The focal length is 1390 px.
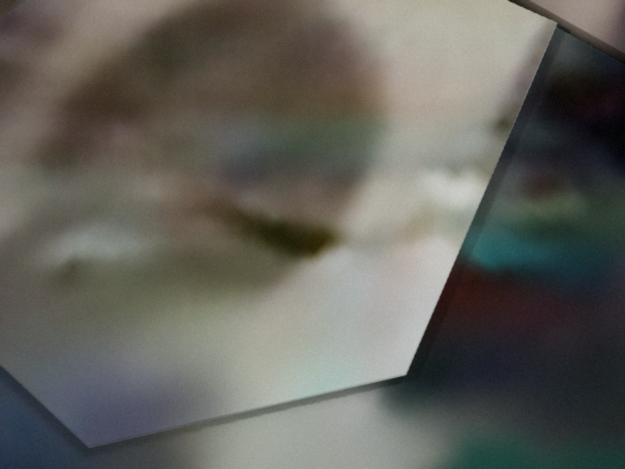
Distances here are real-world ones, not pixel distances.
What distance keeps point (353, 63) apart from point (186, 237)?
59mm

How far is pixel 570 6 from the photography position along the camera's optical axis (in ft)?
1.14

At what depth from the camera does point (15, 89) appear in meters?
0.33

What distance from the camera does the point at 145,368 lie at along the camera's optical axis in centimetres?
32.3

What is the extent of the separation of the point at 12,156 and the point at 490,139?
0.12 meters

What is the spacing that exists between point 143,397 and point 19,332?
1.28 inches

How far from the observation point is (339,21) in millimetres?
339

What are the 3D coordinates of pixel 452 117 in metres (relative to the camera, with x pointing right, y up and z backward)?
(0.034, 0.028, -0.337)

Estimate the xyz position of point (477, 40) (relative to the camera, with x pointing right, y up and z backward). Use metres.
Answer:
(0.041, 0.048, -0.341)

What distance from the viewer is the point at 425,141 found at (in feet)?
1.10

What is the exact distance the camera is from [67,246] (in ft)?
1.07

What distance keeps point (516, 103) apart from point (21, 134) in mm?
120

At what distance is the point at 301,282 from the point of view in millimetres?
328

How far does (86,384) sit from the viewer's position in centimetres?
32.2

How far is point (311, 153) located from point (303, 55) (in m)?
0.02

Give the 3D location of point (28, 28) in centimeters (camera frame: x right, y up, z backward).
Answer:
(-6.9, 4.9, -33.4)

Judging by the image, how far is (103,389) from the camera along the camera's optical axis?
0.32 meters

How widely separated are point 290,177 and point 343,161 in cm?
1.3
